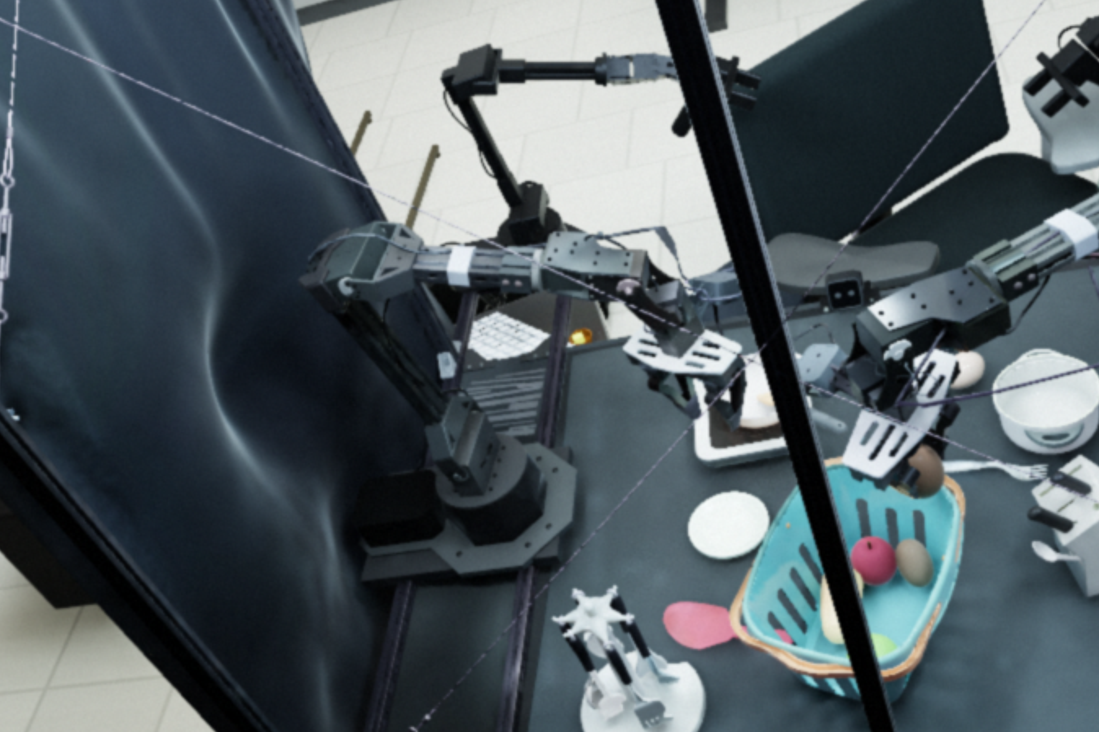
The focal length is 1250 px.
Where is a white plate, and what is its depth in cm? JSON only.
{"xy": [726, 532], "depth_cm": 151.9}
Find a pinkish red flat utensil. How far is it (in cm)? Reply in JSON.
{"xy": [695, 630], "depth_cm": 143.0}
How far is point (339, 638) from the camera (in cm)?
153.9
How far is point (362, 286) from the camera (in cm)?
133.7
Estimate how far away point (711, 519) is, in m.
1.54
